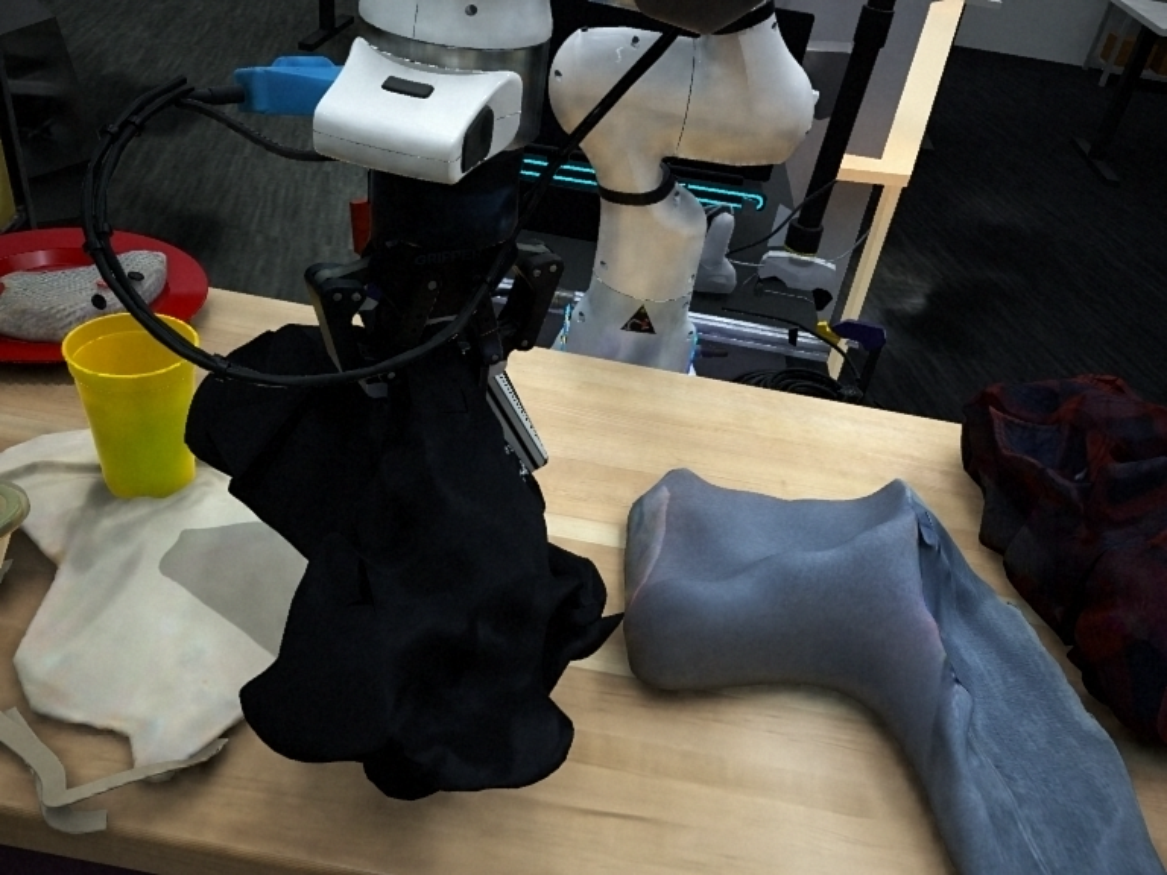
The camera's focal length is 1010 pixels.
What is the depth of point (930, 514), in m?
0.739
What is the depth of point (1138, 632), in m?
0.677
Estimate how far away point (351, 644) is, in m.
0.486
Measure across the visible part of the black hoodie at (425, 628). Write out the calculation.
Real span: about 21.6 cm
Opposite edges: (377, 402), (460, 791)
Span in pixels = sqrt((460 - 377)^2 + (791 - 402)^2) = 398 px
